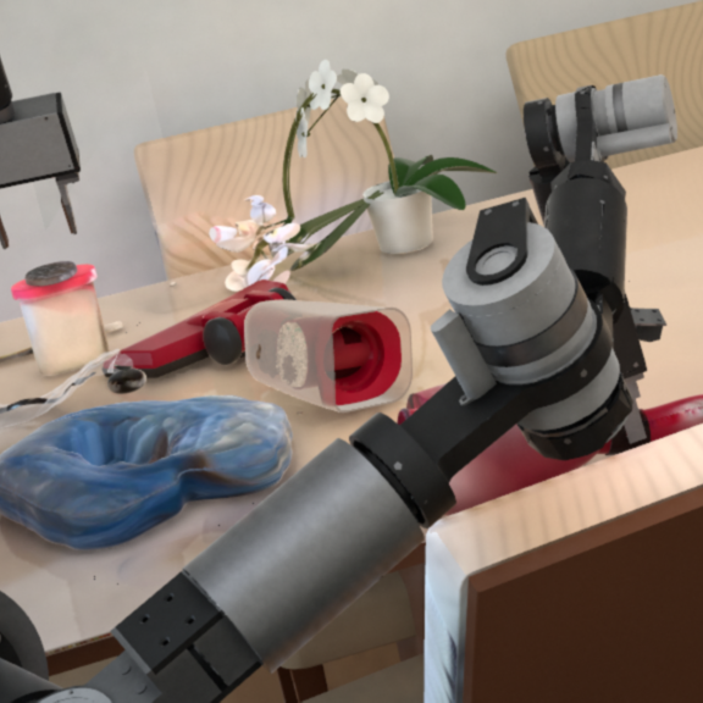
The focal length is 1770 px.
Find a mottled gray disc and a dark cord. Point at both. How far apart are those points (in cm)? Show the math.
Mottled gray disc: at (53, 270), depth ≈ 211.8 cm
Dark cord: at (25, 409), depth ≈ 202.3 cm
Offset in the image plane ≈ 16.4 cm
Depth offset = 211.8 - 202.3 = 9.5 cm
Straight-line distance = sqrt(offset in the image plane^2 + depth offset^2) = sqrt(16.4^2 + 9.5^2) = 19.0 cm
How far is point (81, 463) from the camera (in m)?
1.749
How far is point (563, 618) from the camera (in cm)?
133.3
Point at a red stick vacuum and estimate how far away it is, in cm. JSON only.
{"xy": [230, 326], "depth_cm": 204.0}
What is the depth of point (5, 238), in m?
2.072
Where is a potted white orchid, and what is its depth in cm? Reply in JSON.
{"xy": [387, 211], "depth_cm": 231.6}
